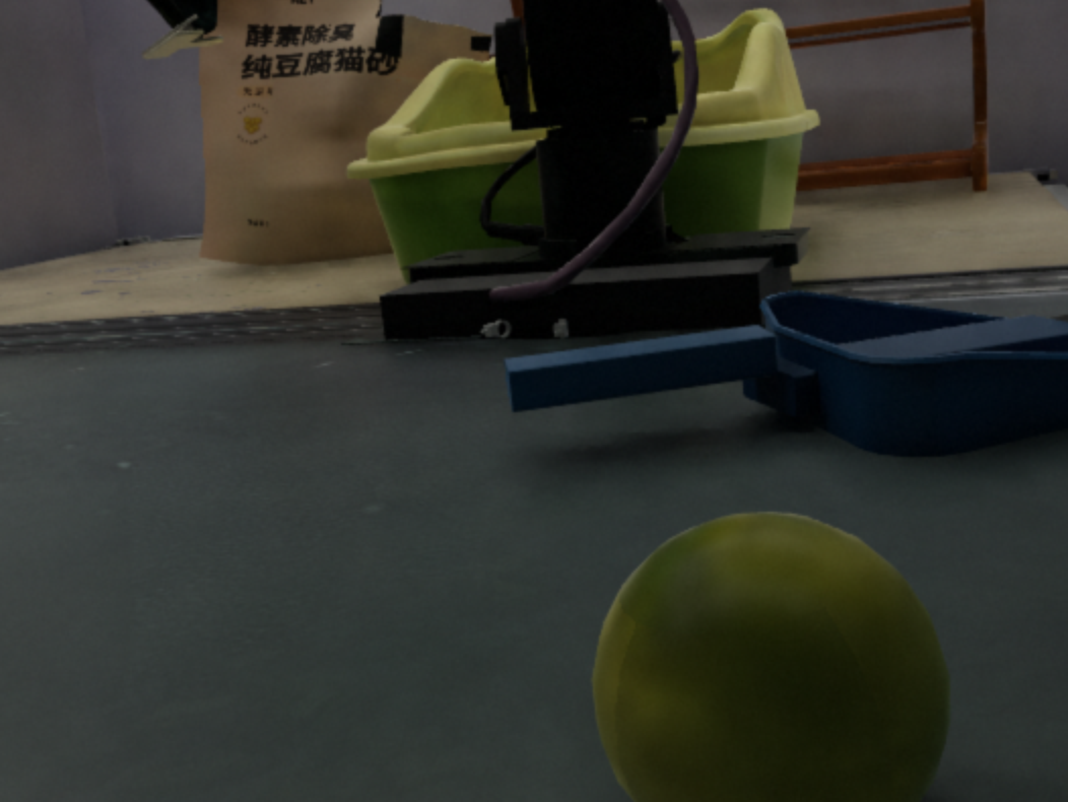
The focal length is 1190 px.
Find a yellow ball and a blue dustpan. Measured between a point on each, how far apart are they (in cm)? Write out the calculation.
Yellow ball: at (701, 650), depth ≈ 13.2 cm
Blue dustpan: at (896, 394), depth ≈ 30.8 cm
Difference across the image ≈ 7.7 cm
Depth difference = 30.8 - 13.2 = 17.6 cm
Straight-line distance = √(difference across the image² + depth difference²) = √(7.7² + 17.6²) = 19.2 cm
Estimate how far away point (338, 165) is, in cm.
102.5
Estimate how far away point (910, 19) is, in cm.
107.9
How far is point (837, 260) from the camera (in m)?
0.72
